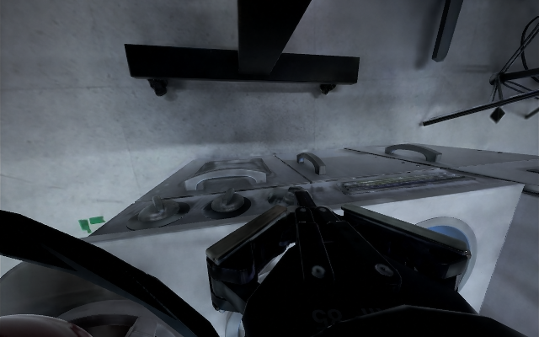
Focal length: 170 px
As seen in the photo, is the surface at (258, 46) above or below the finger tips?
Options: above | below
above
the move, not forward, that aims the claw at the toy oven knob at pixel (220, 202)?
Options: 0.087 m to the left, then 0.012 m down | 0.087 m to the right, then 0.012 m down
0.087 m to the left, then 0.012 m down
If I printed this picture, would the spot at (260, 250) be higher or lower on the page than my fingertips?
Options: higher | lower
lower
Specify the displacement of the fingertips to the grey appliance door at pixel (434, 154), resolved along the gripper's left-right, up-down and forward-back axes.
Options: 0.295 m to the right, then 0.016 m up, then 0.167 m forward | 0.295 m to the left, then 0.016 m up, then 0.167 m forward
0.295 m to the right, then 0.016 m up, then 0.167 m forward
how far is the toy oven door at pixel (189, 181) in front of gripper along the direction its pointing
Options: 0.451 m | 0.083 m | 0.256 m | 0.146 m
0.083 m
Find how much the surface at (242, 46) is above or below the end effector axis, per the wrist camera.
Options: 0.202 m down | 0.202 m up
0.202 m up
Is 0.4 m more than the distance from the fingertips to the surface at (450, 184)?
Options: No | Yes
Yes
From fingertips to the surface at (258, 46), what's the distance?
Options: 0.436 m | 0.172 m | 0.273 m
0.273 m
